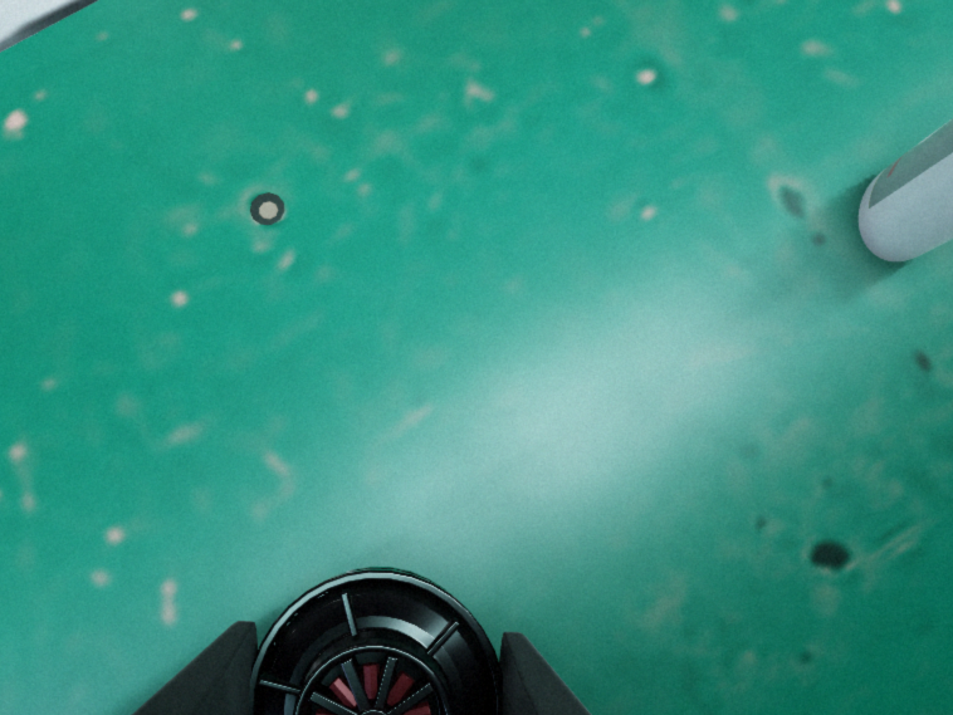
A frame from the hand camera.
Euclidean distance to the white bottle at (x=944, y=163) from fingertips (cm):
14.5
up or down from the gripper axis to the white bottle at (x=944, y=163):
up
